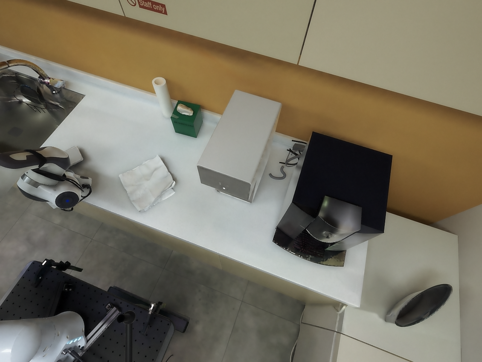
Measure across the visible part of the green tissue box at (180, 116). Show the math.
True size ≈ 19.0 cm
Edges: (164, 113), (202, 122)
Apparent size = sqrt((202 - 164)^2 + (122 - 113)^2) = 39 px
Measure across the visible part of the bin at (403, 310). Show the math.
True size ≈ 26.9 cm
Edges: (387, 322), (452, 289)
Apparent size = sqrt((452 - 387)^2 + (322 - 289)^2) = 73 px
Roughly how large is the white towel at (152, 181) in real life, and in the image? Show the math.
True size ≈ 19.8 cm
Edges: (128, 195), (169, 172)
Apparent size = sqrt((169 - 128)^2 + (195 - 172)^2) = 47 px
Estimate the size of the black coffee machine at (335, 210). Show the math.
True size ≈ 46.8 cm
Edges: (319, 264), (355, 144)
Apparent size = sqrt((355 - 319)^2 + (264 - 144)^2) = 125 px
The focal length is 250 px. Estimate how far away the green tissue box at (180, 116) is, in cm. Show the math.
Depth = focal length * true size / apparent size = 250 * 19.0 / 39 = 121.8 cm
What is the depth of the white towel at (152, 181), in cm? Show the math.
Depth = focal length * true size / apparent size = 250 * 19.8 / 47 = 105.3 cm
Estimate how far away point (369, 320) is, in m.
1.03
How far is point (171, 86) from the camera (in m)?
1.21
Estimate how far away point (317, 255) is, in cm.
97.1
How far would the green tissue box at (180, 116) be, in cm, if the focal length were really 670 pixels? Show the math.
Depth = focal length * true size / apparent size = 670 * 19.0 / 39 = 326.4 cm
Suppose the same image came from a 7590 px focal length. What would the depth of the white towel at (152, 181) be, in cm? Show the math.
Depth = focal length * true size / apparent size = 7590 * 19.8 / 47 = 3197.5 cm
